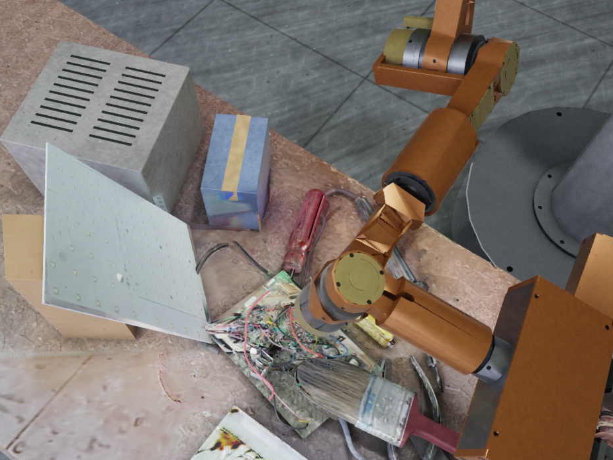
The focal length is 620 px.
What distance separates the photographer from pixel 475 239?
127.9 cm

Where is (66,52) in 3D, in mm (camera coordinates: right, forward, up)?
(-277, 711, 205)

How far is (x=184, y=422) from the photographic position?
2.105 feet

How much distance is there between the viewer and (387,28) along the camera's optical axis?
2016 mm

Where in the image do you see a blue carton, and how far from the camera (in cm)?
[241, 141], 70.6 cm

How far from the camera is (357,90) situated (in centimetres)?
189.0

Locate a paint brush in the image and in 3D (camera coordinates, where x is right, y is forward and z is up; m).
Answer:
(358, 393), at (0.052, 0.615, -0.163)

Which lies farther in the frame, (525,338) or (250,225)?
(250,225)

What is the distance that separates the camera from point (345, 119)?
1.836 meters

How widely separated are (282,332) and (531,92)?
154.1cm

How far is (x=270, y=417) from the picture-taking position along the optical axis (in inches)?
25.40

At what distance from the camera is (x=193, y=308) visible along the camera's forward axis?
671 millimetres

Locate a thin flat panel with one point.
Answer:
(148, 251)

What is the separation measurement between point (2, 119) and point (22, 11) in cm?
20.3

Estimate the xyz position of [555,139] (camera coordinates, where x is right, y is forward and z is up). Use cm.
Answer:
(56.4, 139.2, 20.4)

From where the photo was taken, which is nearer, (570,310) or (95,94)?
(570,310)

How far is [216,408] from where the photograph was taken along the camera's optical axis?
64.9 centimetres

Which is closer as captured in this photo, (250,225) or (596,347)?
(596,347)

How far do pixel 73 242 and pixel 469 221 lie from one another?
3.053ft

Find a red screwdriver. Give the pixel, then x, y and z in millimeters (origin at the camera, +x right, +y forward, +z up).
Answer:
[306, 233], at (0, 718, -5)

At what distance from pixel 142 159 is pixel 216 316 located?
192mm
